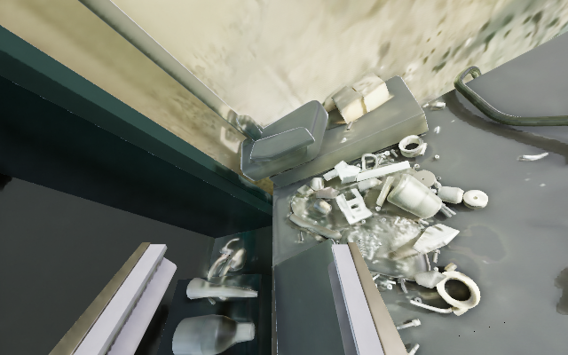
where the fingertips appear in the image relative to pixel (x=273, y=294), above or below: above
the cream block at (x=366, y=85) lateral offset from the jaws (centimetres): right: 13.5
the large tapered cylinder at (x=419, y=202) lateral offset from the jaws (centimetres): right: 14.9
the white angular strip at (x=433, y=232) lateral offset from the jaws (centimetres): right: 16.1
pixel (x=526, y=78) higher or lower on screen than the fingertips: higher
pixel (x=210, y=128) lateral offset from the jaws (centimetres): left: 11.8
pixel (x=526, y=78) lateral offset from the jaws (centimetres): right: 28.5
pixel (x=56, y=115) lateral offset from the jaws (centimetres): left: 27.9
